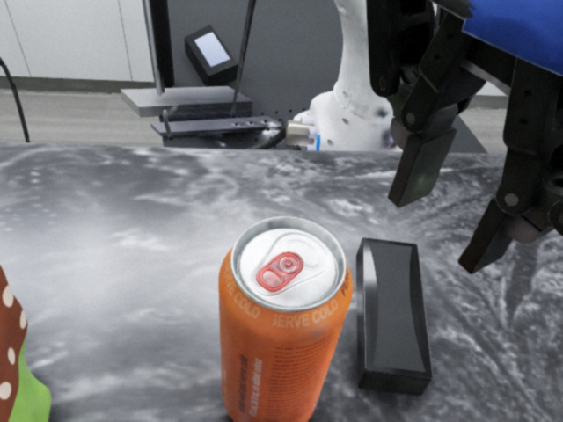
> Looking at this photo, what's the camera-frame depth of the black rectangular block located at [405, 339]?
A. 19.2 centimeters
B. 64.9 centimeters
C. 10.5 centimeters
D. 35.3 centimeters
D
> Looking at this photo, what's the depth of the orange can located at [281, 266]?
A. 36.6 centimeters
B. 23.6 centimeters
B
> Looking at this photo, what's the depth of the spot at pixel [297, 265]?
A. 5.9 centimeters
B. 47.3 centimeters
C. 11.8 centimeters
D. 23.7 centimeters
D
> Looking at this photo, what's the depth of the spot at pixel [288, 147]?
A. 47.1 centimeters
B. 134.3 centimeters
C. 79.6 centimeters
C
